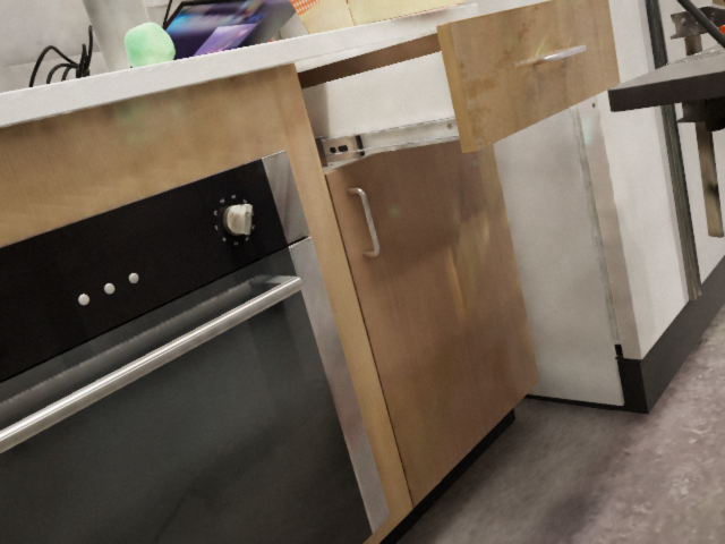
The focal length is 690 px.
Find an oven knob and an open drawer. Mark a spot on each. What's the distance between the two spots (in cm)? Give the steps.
Oven knob: at (235, 217), depth: about 83.9 cm
Open drawer: at (526, 45), depth: about 91.1 cm
Difference in the image plane: about 43.9 cm
Depth difference = 91.1 - 83.9 = 7.2 cm
Total distance = sqrt(difference in the image plane^2 + depth difference^2) = sqrt(43.9^2 + 7.2^2) = 44.5 cm
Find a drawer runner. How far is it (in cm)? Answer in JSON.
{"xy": [350, 145], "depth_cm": 98.7}
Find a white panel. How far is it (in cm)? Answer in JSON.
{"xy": [649, 288], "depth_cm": 141.5}
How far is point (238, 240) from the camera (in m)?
0.858
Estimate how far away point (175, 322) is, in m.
0.793
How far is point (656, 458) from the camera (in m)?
1.296
